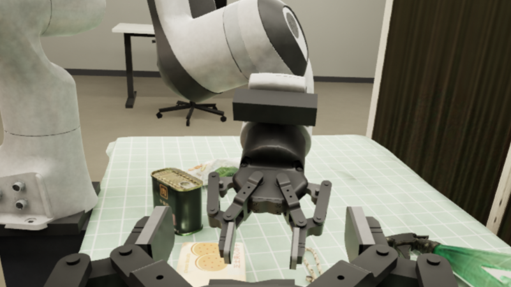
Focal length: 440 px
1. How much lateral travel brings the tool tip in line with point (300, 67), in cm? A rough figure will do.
Right: 4cm.
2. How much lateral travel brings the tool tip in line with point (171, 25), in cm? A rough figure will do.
Left: 12cm.
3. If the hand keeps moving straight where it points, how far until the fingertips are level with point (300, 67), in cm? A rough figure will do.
36cm.
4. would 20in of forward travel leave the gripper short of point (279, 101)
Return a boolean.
False
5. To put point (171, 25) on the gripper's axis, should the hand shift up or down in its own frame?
Up.
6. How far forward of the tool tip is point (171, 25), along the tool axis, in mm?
372mm.
